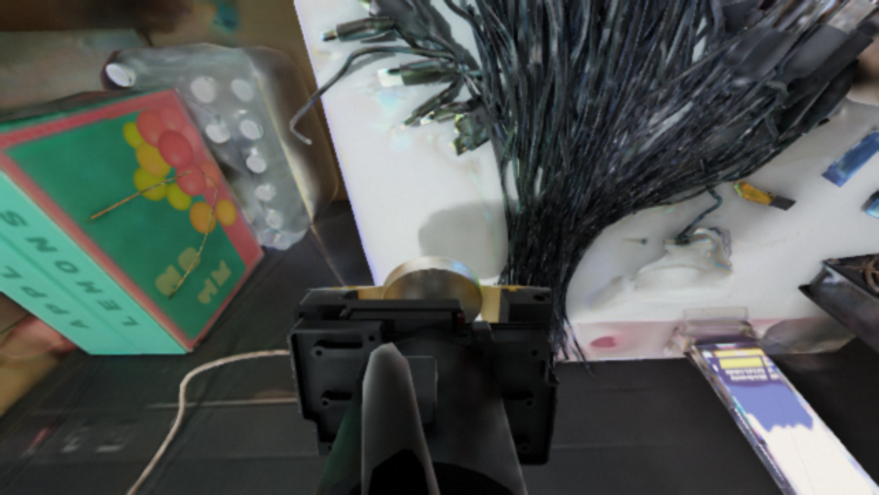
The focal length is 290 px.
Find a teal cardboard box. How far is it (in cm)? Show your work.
Pixel: (155, 239)
Endpoints: (130, 90), (136, 353)
Span in the image = sqrt((136 - 130)**2 + (353 - 90)**2) = 263 px
Physical span ~ 37.2 cm
Distance = focal length * physical span / span in the image = 290 * 37.2 / 263 = 41.0 cm
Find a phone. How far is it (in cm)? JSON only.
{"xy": [773, 414], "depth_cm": 27.3}
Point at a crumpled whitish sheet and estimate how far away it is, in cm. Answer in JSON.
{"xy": [688, 274], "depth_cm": 25.1}
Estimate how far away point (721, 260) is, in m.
0.24
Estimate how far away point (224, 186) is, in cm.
52.1
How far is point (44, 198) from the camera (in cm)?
29.5
